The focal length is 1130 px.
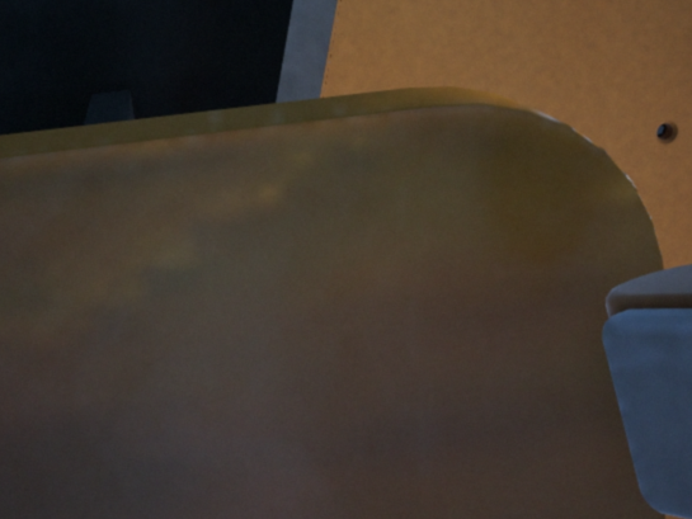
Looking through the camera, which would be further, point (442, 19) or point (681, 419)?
point (442, 19)

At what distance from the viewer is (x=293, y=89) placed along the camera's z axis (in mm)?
657

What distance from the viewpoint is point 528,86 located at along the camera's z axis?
1.932 feet

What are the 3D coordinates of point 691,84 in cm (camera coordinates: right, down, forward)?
(18.3, -9.3, 60.4)

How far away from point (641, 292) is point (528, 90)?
18.87 inches

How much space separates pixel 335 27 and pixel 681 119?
0.637ft

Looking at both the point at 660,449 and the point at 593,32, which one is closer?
the point at 660,449

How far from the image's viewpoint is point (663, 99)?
604 mm

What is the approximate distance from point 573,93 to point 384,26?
4.24 inches

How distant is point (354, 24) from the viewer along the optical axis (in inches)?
22.20

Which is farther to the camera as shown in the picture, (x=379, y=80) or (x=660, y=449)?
(x=379, y=80)

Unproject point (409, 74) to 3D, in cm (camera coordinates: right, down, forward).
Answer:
(3.2, -9.4, 57.6)

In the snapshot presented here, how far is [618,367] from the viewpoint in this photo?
0.122m

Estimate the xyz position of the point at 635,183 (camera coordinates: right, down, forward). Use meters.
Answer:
(0.156, -0.041, 0.615)

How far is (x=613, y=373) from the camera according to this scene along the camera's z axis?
0.123 m

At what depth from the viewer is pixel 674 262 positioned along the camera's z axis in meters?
0.633

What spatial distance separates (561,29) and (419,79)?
78 mm

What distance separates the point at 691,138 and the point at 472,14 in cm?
14.1

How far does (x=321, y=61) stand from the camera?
579 mm

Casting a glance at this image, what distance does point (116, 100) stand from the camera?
2.654 ft
